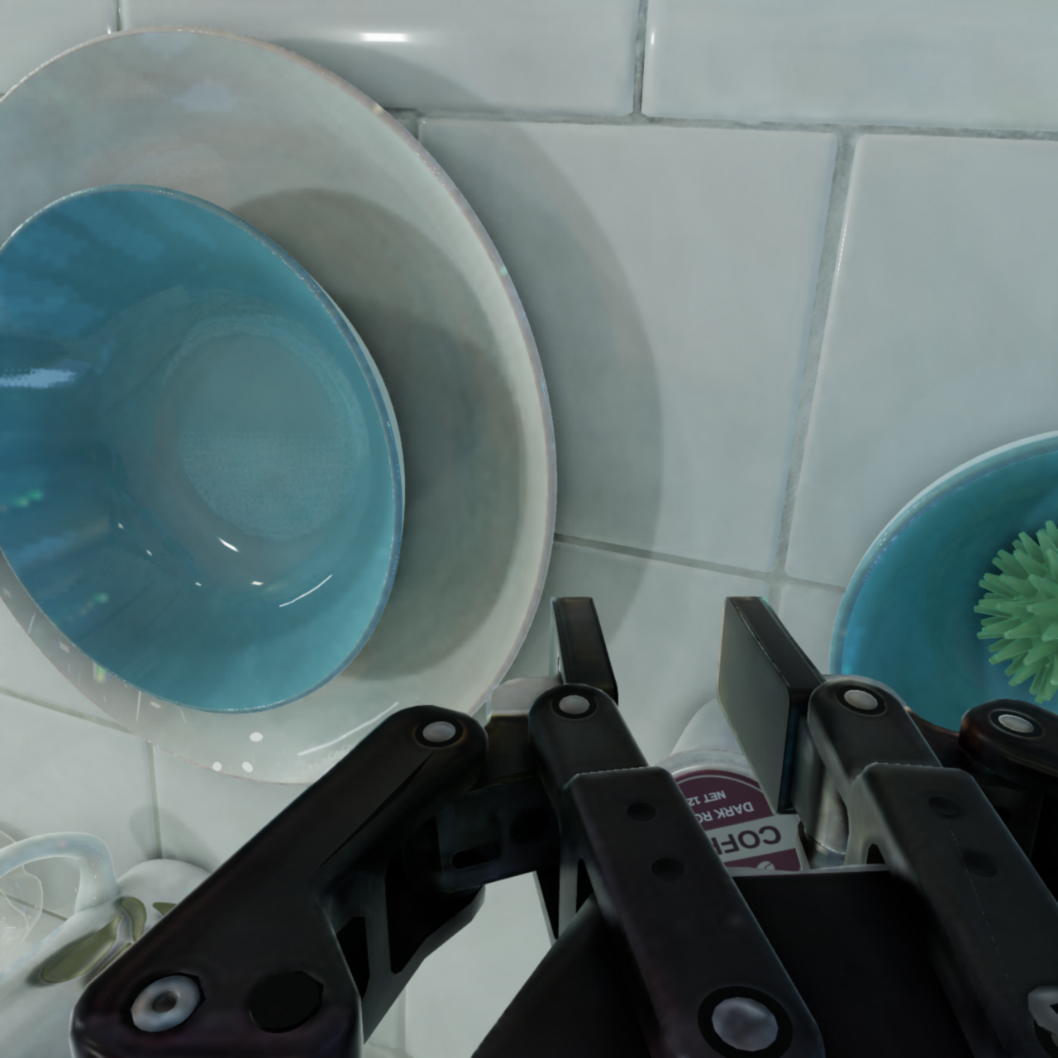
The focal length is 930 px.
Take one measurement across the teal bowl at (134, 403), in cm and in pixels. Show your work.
Physical size ≈ 14.3 cm
Opposite edges: (202, 199), (202, 711)
Size in pixels = 711 - 199 = 512 px
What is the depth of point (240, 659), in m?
0.28
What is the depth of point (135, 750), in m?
0.36
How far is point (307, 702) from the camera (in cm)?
30.6
